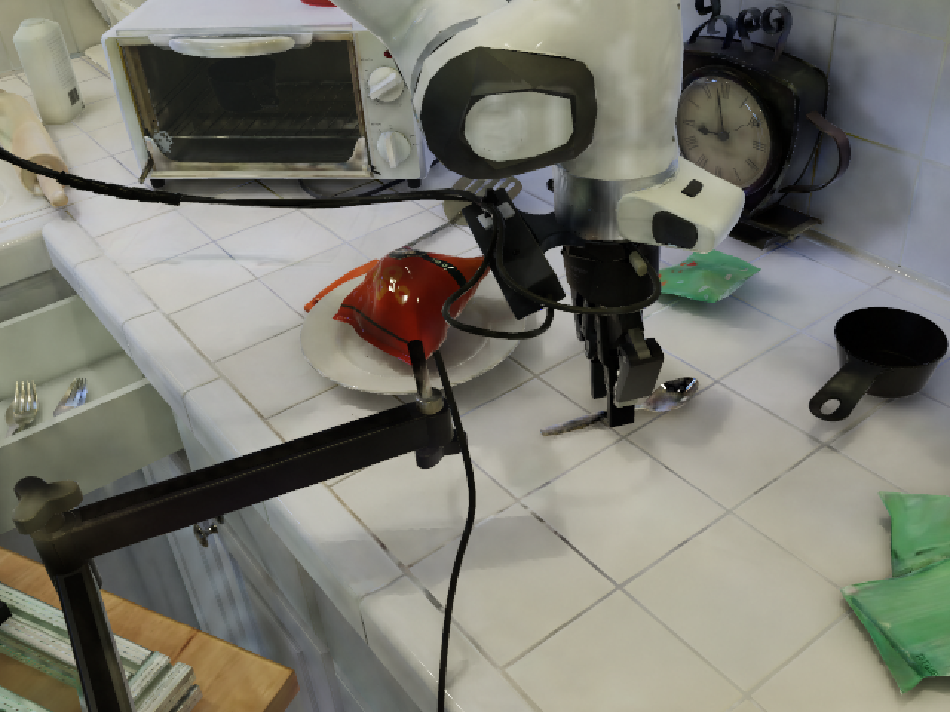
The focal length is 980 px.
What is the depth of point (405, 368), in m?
0.885
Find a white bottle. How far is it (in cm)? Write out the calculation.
Position in the image: (49, 73)
Edges: (26, 78), (71, 63)
Size in the image = √((71 - 26)² + (78 - 63)²) = 47 px
Actual size ≈ 6.9 cm
Distance = focal length × actual size / size in the image = 980 × 6.9 / 47 = 143.9 cm
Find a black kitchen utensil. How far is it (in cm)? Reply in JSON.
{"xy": [883, 368], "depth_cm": 78.3}
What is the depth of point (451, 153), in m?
0.612
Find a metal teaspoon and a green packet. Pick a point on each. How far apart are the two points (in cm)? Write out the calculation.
Metal teaspoon: pixel (676, 390), depth ≈ 83.3 cm
Green packet: pixel (695, 281), depth ≈ 93.3 cm
Difference across the image ≈ 10.9 cm
Depth difference = 93.3 - 83.3 = 10.0 cm
Straight-line distance = √(difference across the image² + depth difference²) = √(10.9² + 10.0²) = 14.8 cm
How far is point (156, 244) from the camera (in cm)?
113.1
